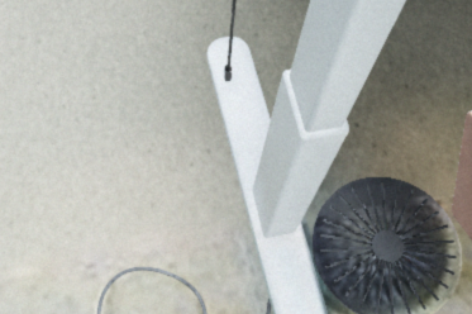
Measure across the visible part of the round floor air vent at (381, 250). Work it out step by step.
Actual size ~ 21.9 cm
Edges: (312, 250), (461, 250)
Apparent size = 461 - 312 = 149 px
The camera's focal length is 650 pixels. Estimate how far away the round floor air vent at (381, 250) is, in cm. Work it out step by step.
Depth = focal length * actual size / apparent size = 650 * 21.9 / 149 = 95.5 cm
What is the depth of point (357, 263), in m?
0.945
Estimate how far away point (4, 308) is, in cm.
93.0
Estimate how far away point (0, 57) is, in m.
1.116
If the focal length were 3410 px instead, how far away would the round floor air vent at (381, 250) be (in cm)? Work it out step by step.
Depth = focal length * actual size / apparent size = 3410 * 21.9 / 149 = 501.2 cm
